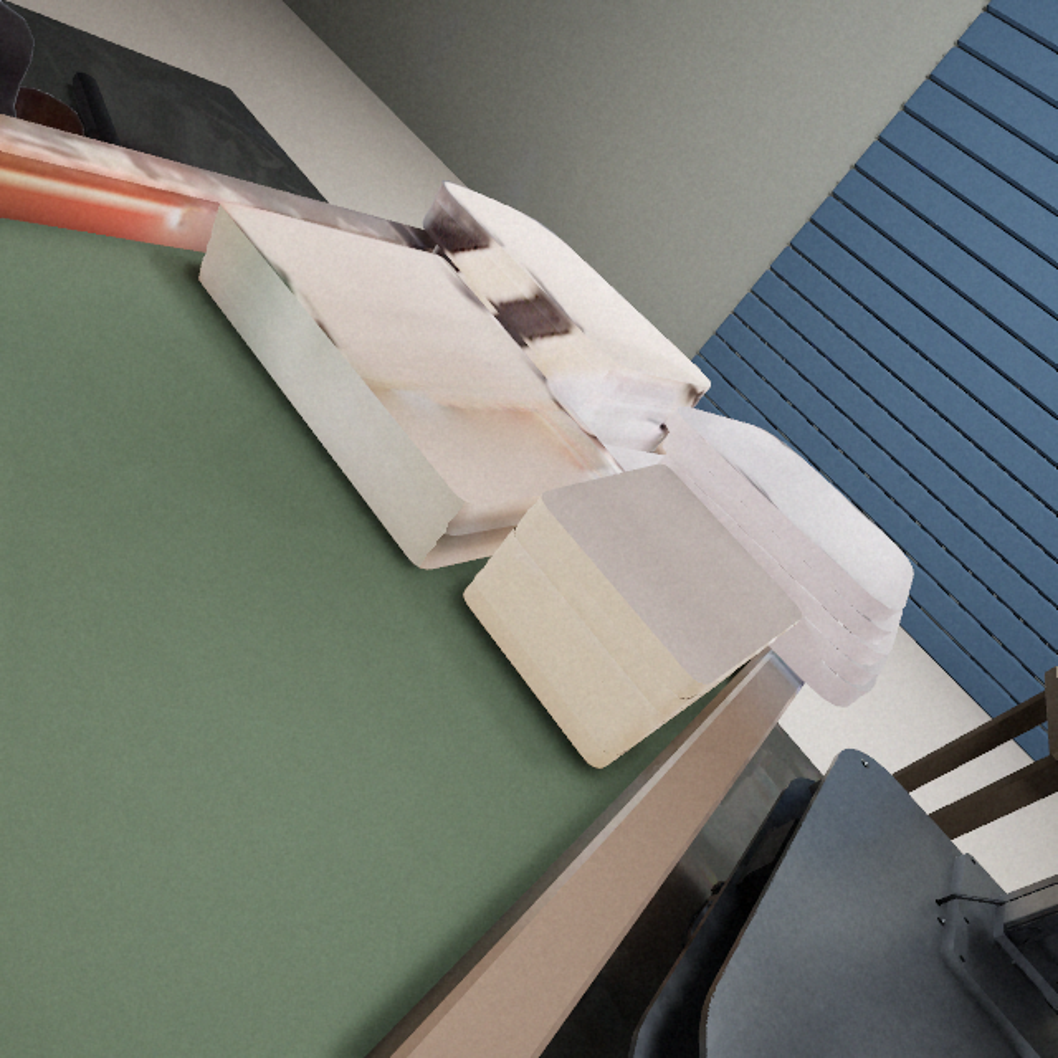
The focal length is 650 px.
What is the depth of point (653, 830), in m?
0.199
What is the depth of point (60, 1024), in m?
0.125
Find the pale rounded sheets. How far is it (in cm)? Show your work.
Pixel: (817, 645)
Edge pixels: (795, 634), (879, 674)
Span in the image = sqrt((879 - 795)^2 + (674 - 634)^2) = 93 px
Real span ≈ 4.3 cm
Depth = focal length * real span / span in the image = 650 * 4.3 / 93 = 30.1 cm
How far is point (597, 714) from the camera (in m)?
0.238
